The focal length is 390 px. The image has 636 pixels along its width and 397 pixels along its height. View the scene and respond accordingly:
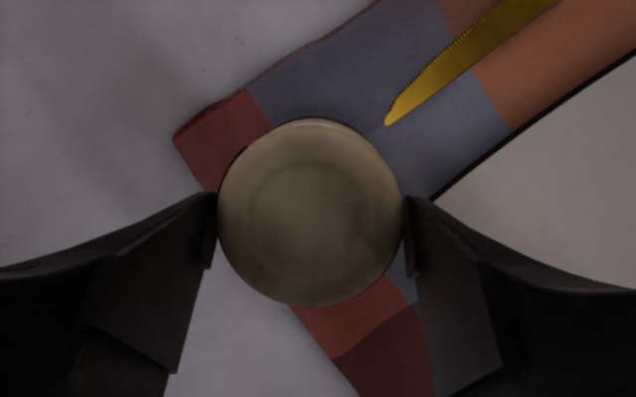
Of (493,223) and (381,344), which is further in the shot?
(381,344)

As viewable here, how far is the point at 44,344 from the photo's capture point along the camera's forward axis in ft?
0.225

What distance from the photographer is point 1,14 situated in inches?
8.98

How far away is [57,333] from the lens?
72mm

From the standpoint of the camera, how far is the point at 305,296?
143 mm

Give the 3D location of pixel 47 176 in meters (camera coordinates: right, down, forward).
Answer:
(-0.168, -0.014, 0.244)

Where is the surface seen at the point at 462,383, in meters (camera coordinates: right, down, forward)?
(0.035, 0.045, 0.095)

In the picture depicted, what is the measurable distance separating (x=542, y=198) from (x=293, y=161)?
0.155 metres

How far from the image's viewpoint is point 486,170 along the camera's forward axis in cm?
20.8

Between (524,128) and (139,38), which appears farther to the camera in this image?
(139,38)

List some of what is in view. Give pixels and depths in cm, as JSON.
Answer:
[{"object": "knife", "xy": [433, 76], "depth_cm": 21.4}, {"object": "cream cup", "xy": [332, 202], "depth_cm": 13.9}]

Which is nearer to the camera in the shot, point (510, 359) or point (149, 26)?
point (510, 359)

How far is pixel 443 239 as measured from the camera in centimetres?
10.5

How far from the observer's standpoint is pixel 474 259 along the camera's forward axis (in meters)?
0.087

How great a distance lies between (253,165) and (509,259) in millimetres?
85

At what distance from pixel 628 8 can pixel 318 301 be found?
22.0 cm

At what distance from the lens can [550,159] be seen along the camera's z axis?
0.692 ft

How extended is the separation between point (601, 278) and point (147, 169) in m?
0.274
